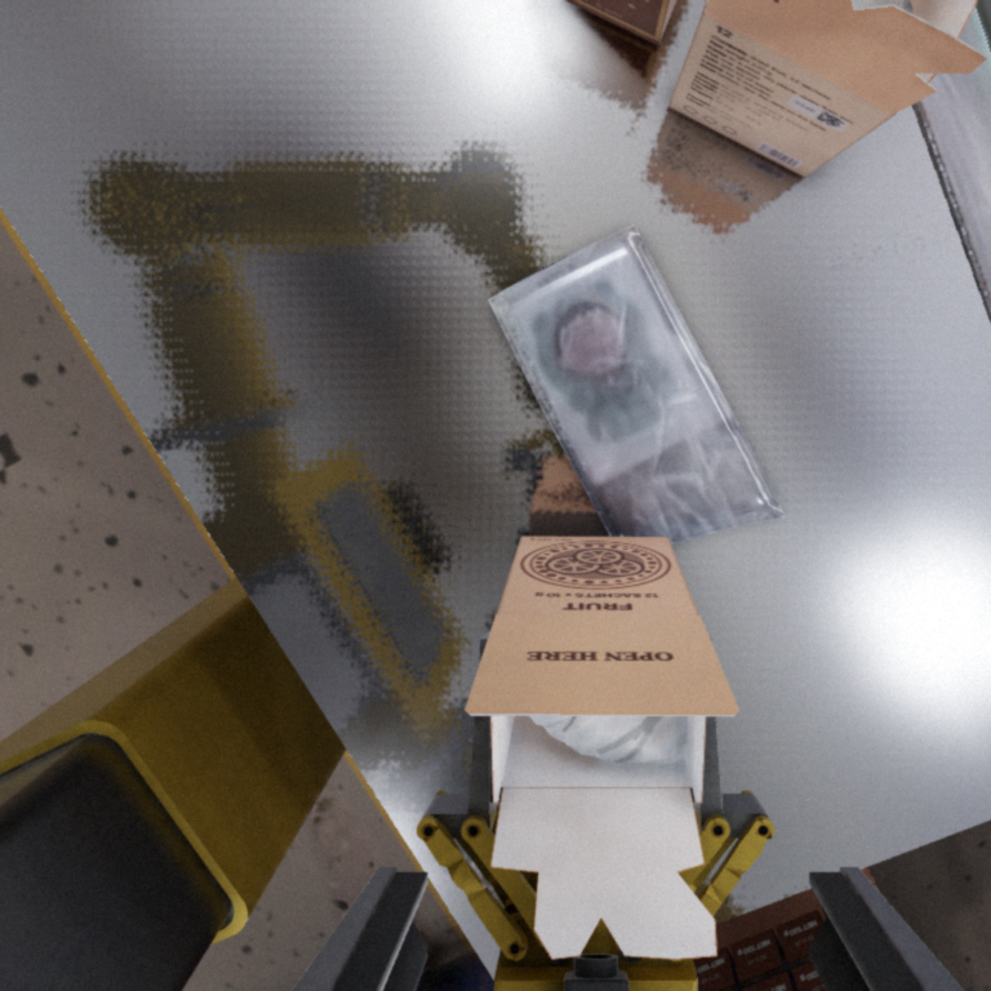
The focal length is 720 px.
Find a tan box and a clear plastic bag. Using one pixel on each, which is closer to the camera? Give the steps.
Tan box: at (626, 705), depth ≈ 19.2 cm
Clear plastic bag: at (598, 387), depth ≈ 35.7 cm
Depths: 19.2 < 35.7
Answer: tan box
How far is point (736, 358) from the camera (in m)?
0.361
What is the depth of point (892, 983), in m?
0.130
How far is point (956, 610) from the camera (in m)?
0.392
